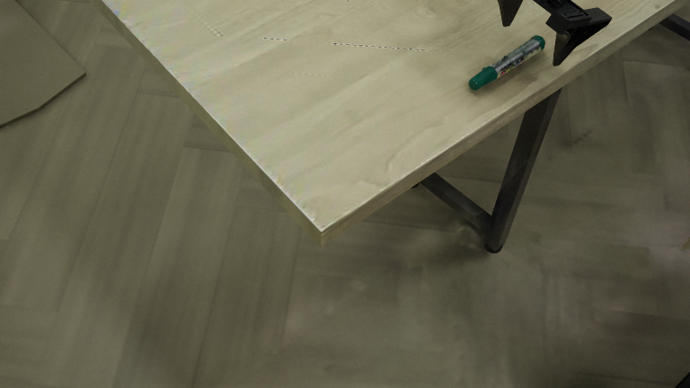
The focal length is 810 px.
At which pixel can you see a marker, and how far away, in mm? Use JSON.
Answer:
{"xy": [520, 57], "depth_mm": 941}

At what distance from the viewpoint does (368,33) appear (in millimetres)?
978

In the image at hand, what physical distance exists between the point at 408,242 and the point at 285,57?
755 millimetres

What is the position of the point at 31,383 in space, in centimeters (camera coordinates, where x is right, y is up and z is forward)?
(-55.2, -33.3, 141.9)

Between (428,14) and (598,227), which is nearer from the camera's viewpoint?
(428,14)

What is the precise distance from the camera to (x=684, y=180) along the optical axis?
5.758 feet

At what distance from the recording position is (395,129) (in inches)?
34.93

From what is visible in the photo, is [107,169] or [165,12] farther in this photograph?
[107,169]

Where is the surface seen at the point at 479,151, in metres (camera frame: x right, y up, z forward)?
(0.297, 0.094, 1.781)

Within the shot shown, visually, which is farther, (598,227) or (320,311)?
(598,227)

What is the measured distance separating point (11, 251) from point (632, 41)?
1525mm

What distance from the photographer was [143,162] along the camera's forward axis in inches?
67.84

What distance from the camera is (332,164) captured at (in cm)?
85.4

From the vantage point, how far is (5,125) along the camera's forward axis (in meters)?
1.763

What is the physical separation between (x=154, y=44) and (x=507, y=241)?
92.7 cm

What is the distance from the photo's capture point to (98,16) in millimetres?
1988

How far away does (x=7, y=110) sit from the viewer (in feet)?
5.838

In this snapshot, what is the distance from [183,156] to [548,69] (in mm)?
982
